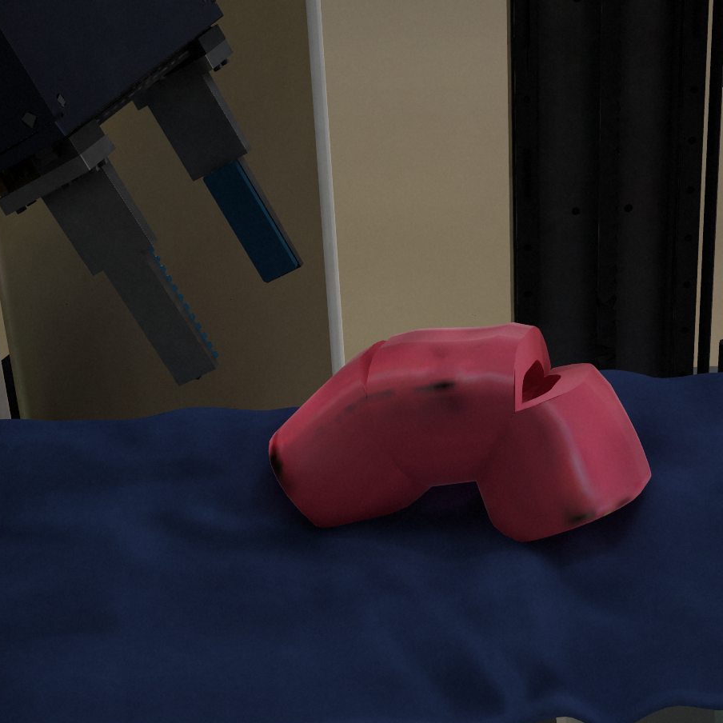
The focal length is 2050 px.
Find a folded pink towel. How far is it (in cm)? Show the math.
Pixel: (585, 448)
Edge pixels: (268, 449), (632, 424)
Size in the image = √((632 − 268)² + (449 − 424)²) = 365 px
True size ≈ 14.2 cm
Distance = focal length × true size ÷ size in the image = 2050 × 14.2 ÷ 365 = 79.8 cm
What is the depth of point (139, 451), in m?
0.848
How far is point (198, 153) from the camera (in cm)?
80.5
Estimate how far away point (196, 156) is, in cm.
80.6
